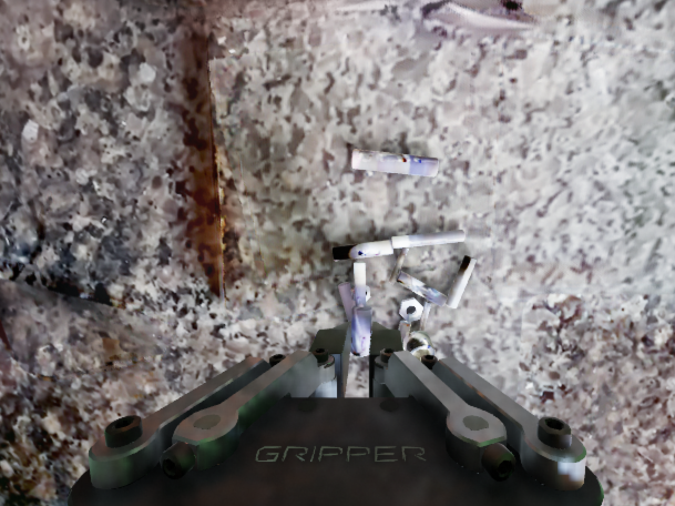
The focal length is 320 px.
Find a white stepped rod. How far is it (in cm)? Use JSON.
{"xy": [450, 238], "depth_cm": 17.3}
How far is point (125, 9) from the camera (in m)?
0.164
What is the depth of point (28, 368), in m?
0.188
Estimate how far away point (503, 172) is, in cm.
17.6
